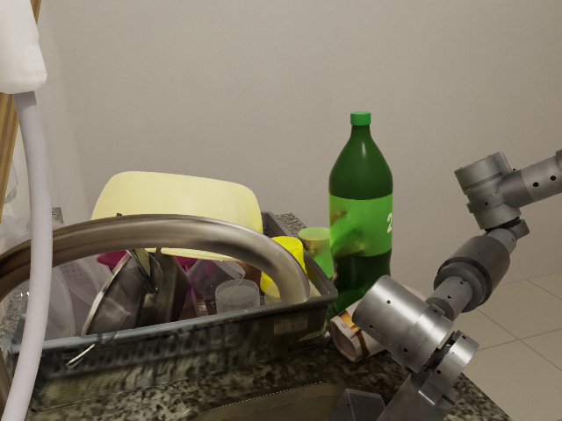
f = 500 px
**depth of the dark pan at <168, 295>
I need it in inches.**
26.3 inches

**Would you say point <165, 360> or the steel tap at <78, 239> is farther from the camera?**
Point <165, 360>

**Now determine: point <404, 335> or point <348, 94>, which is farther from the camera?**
Point <348, 94>

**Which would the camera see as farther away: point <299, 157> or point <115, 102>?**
Point <299, 157>

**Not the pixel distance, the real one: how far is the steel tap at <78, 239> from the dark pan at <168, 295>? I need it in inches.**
15.8 inches

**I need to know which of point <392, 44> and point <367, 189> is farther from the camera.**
Point <392, 44>

